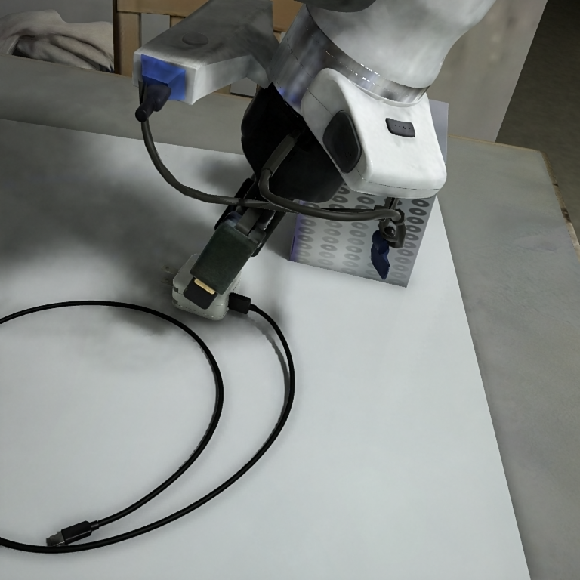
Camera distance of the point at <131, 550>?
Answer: Around 40.0 cm
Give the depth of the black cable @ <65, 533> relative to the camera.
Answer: Around 39.5 cm
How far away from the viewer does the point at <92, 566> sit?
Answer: Around 39.0 cm
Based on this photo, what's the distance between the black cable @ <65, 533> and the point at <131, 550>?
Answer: Around 3.8 cm
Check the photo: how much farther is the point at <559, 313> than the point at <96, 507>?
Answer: Around 21.3 cm
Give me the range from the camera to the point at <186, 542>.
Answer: Around 40.9 cm
